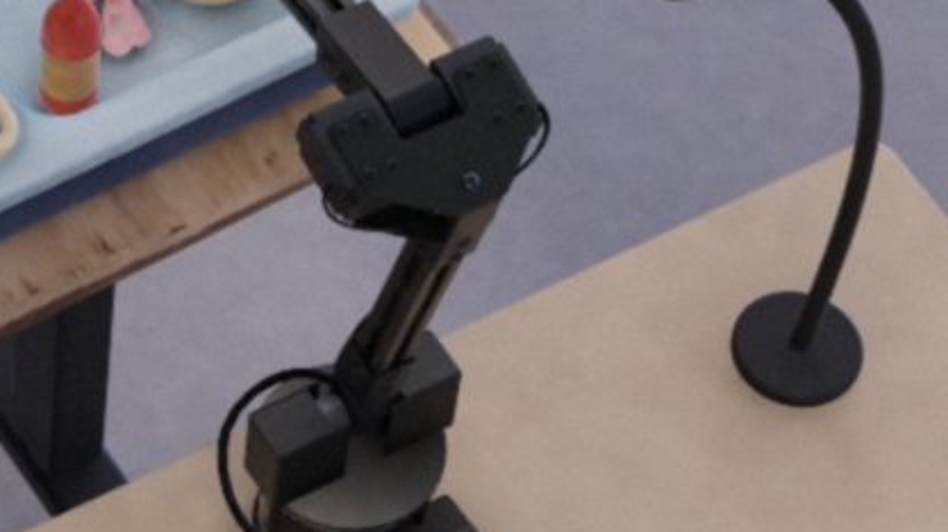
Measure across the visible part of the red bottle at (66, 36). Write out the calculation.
Actual size ≈ 3.3 cm
Edges: (38, 36), (102, 38)
Size in pixels = √((102 - 38)² + (38 - 36)²) = 64 px
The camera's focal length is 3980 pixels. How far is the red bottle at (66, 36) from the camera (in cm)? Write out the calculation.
Depth = focal length · actual size / size in pixels = 3980 · 3.3 / 64 = 205.2 cm
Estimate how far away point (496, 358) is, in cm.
214.8
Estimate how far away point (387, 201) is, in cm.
174.5
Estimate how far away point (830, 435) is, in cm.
213.3
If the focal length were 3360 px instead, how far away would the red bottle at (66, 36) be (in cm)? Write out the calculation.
Depth = focal length · actual size / size in pixels = 3360 · 3.3 / 64 = 173.2 cm
